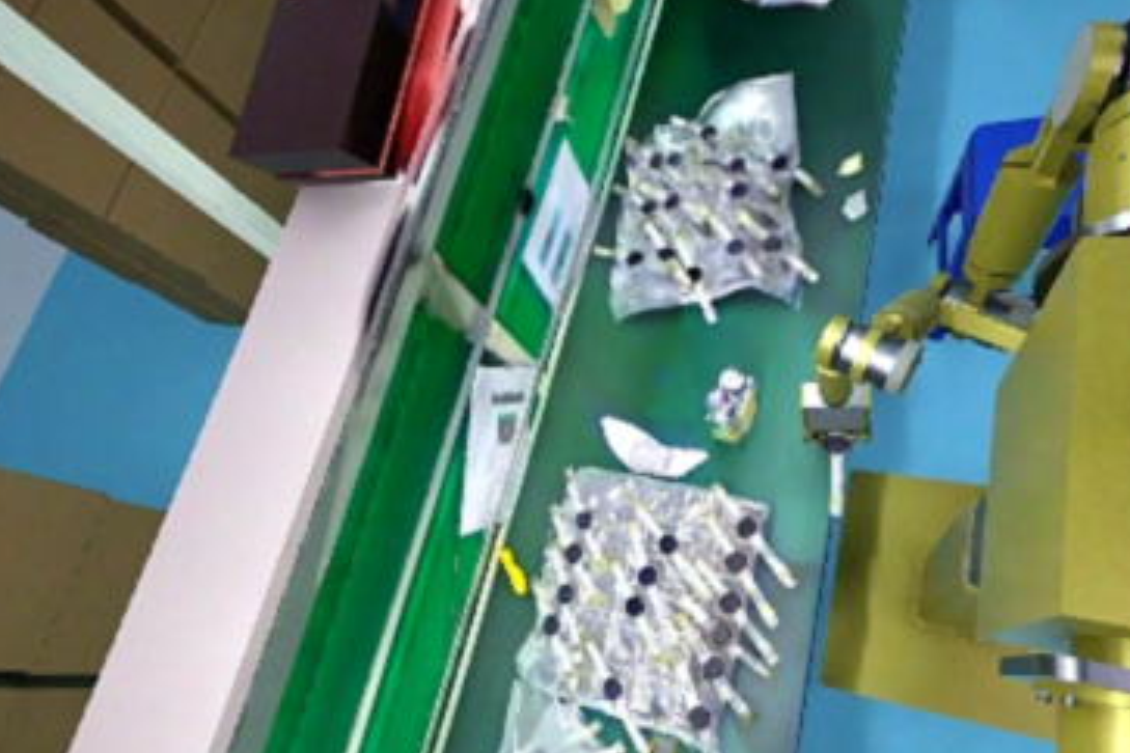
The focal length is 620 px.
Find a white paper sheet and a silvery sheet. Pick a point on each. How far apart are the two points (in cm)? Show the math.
White paper sheet: at (487, 396), depth ≈ 107.3 cm
Silvery sheet: at (649, 701), depth ≈ 101.6 cm
Gap in the image plane ≈ 57.7 cm
Depth gap = 107.3 - 101.6 = 5.7 cm
Total distance = √(gap in the image plane² + depth gap²) = √(57.7² + 5.7²) = 58.0 cm
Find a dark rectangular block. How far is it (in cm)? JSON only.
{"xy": [334, 70], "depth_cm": 76.6}
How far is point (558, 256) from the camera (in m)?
1.242
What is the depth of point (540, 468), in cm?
123.3
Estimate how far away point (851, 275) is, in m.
1.153
